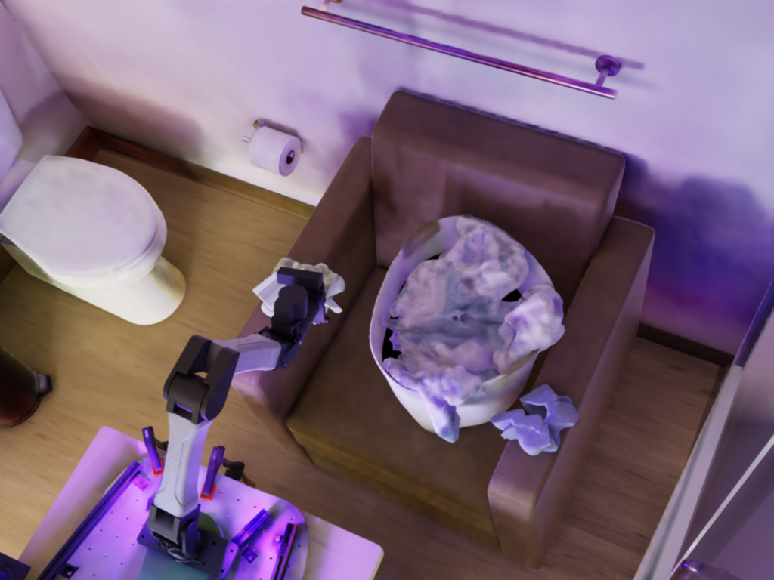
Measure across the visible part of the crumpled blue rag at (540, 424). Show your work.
Real size ~ 12.9 cm
Opposite edges: (522, 397), (557, 449)
Size in pixels = sqrt((557 - 522)**2 + (449 - 397)**2) = 63 px
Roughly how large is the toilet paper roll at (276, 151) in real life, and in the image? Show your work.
Real size ~ 15.1 cm
Opposite edges: (250, 142), (298, 160)
Size in pixels = sqrt((298 - 250)**2 + (160 - 142)**2) = 51 px
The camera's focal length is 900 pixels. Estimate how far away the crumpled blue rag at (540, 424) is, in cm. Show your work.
Distance = focal length * real size / size in pixels = 900 * 12.9 / 63 = 184.3 cm
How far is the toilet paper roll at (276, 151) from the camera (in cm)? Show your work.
Distance = focal length * real size / size in pixels = 900 * 15.1 / 51 = 266.5 cm
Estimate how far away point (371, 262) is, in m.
2.363
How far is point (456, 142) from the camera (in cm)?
201.0
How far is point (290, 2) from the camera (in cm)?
203.0
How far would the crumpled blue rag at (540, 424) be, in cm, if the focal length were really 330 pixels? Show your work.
Distance = focal length * real size / size in pixels = 330 * 12.9 / 63 = 67.6 cm
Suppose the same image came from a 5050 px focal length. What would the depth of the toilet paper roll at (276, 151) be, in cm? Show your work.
Distance = focal length * real size / size in pixels = 5050 * 15.1 / 51 = 1495.2 cm
